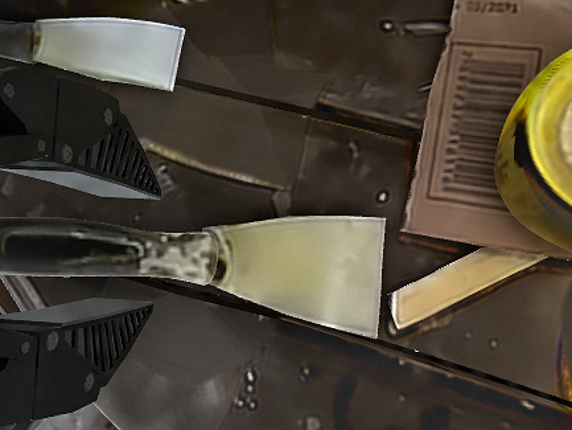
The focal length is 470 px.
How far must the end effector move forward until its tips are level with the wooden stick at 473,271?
Roughly 1.9 centimeters ahead of the tips.

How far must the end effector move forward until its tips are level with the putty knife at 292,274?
Roughly 1.7 centimeters ahead of the tips.

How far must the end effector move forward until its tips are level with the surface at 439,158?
Roughly 2.0 centimeters ahead of the tips.

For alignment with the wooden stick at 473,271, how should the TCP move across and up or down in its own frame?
It's 15.3 centimeters right and 1.0 centimeters down in the gripper's frame.

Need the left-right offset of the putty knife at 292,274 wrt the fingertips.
7.0 centimeters right, roughly.

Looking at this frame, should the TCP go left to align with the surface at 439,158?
No.

